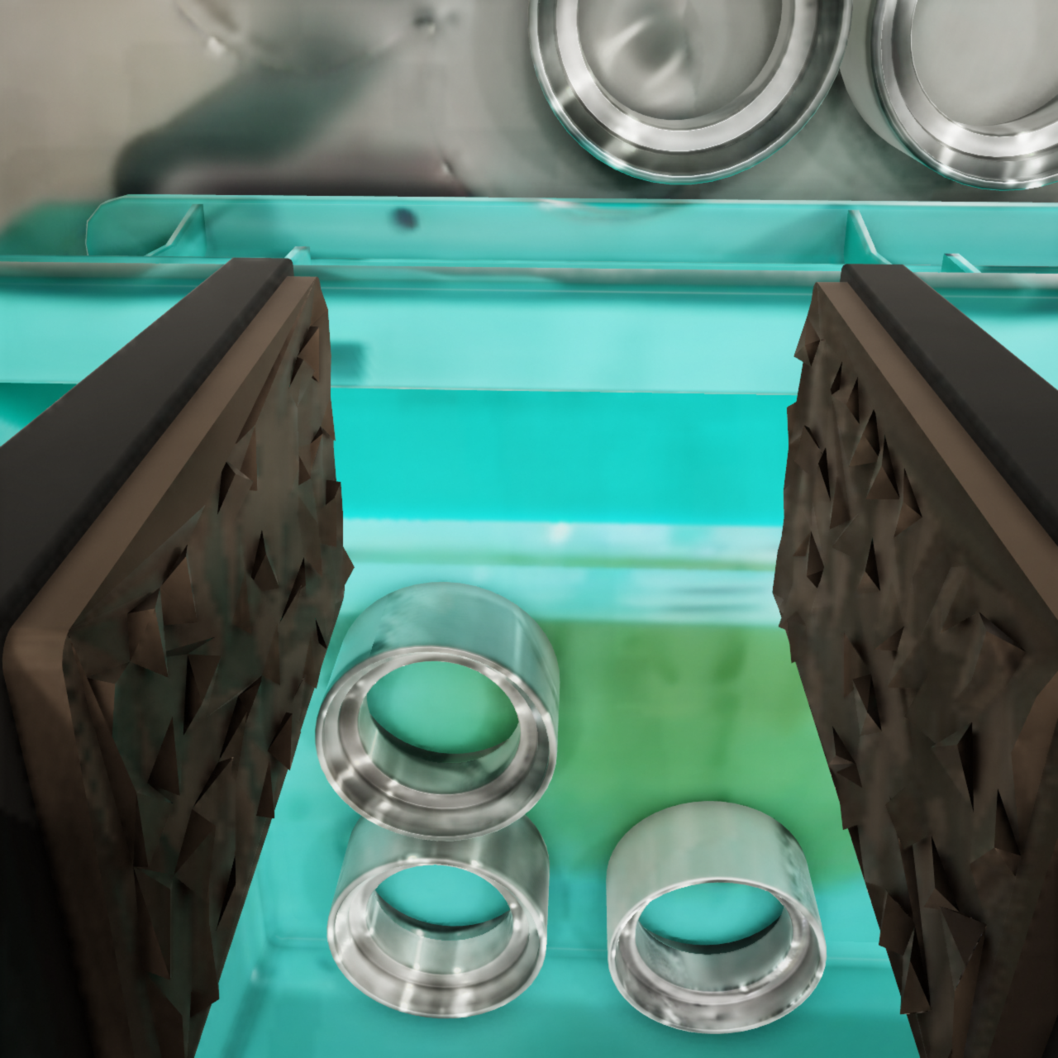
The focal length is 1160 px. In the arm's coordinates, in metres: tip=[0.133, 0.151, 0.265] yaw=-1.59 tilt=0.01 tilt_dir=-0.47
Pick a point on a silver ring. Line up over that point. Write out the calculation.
Silver ring: at (642, 154)
Spot straight below the gripper: (558, 91)
Offset right in the picture ~ 0.021 m
Offset up in the picture ~ -0.014 m
Picture right, in the arm's axes = (cos(yaw), sin(yaw)) = (cos(-1.59), sin(-1.59)) = (-0.019, -1.000)
Picture up, in the arm's axes = (-sin(yaw), cos(yaw)) = (1.000, -0.019)
Move = offset right * picture right + offset up * picture up = 0.021 * (-0.019, -1.000) + (-0.014) * (1.000, -0.019) = (-0.014, -0.021) m
New position = tip + move = (0.133, 0.151) + (-0.014, -0.021) = (0.119, 0.130) m
Length of the move = sqrt((-0.014)**2 + (-0.021)**2) = 0.025 m
Already lined up (within 0.02 m)? 0.025 >= 0.02, so no
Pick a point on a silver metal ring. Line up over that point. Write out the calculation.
Silver metal ring: at (656, 983)
Spot straight below the gripper: (558, 91)
Offset right in the picture ~ 0.039 m
Offset up in the picture ~ -0.293 m
Picture right, in the arm's axes = (cos(yaw), sin(yaw)) = (cos(-1.59), sin(-1.59)) = (-0.019, -1.000)
Picture up, in the arm's axes = (-sin(yaw), cos(yaw)) = (1.000, -0.019)
Move = offset right * picture right + offset up * picture up = 0.039 * (-0.019, -1.000) + (-0.293) * (1.000, -0.019) = (-0.294, -0.033) m
New position = tip + move = (0.133, 0.151) + (-0.294, -0.033) = (-0.161, 0.118) m
Length of the move = sqrt((-0.294)**2 + (-0.033)**2) = 0.296 m
Already lined up (within 0.02 m)? 0.296 >= 0.02, so no
